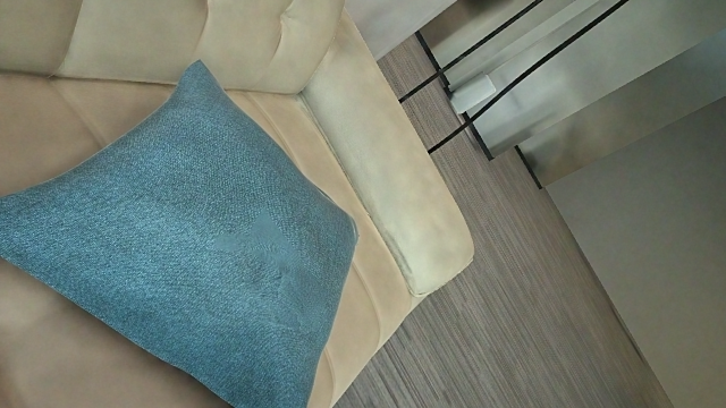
Estimate the distance between the camera and the spot at pixel (74,54). Give it in millimetres. Number only. Answer: 588
How much extra distance from the camera does the spot at pixel (193,26) have compared with the spot at pixel (263,398), in millimetres? Number only. Answer: 191
How far away from the viewer does the blue cushion near (165,204) sit, in millimetres? Number only. Answer: 460
what depth is the spot at pixel (30,221) at
Give it in millimetres. Number only. Answer: 401
Depth ordering question: the spot at pixel (168,323) in front of the spot at pixel (269,3) relative to the camera? Answer: Yep
What's the 3D distance the blue cushion near (165,204) to the spot at pixel (193,26), in millimetres? Number only. Answer: 373
In this picture, how far from the camera is the spot at pixel (65,308), in millimetres? Number only. Answer: 452
Say how far the spot at pixel (269,3) is from the spot at pixel (74,54). Give it in millimetres. Number only. Answer: 339
